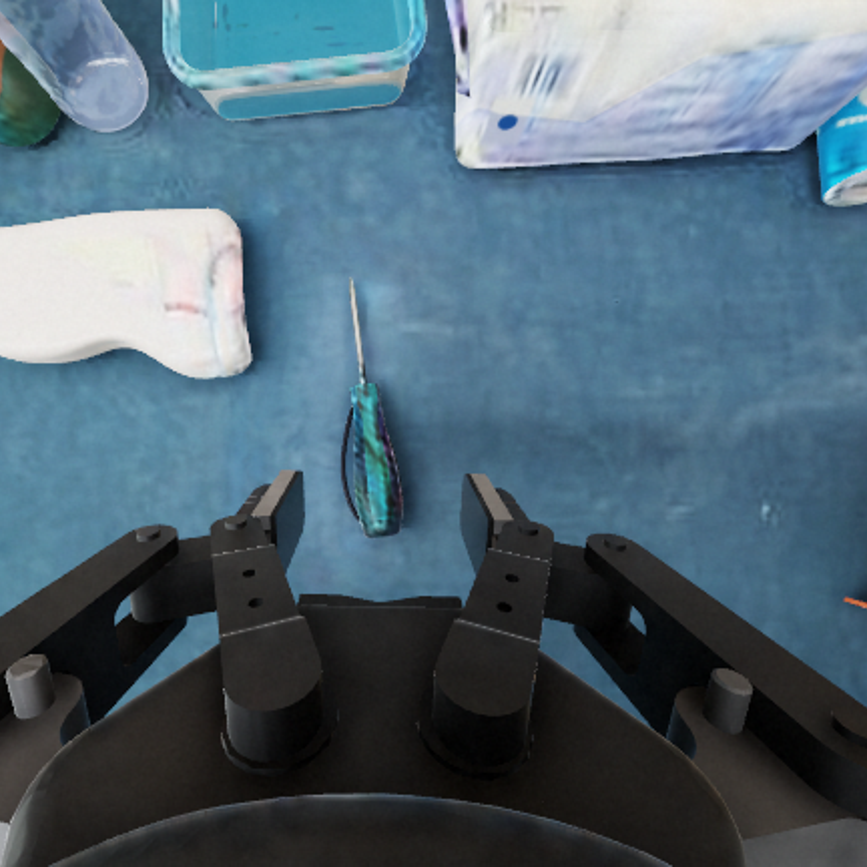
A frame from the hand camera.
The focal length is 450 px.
how far till the fingertips are even with the clear blue plastic food box @ column 356, row 87
(Unit: cm)
Approximately 17.6 centimeters
In the wrist view, how should the gripper be shifted to sit in line with the clear blue plastic food box @ column 356, row 87 (cm)?
Left: 1.7 centimeters, up: 18.9 centimeters
What's the move from fingertips to the clear water bottle @ column 87, row 65, per gripper axis (cm)?
Left: 16.4 centimeters, up: 19.1 centimeters, forward: 15.4 centimeters
If you want to line up with the spot at pixel column 83, row 358, is it a left or a right move?
Left
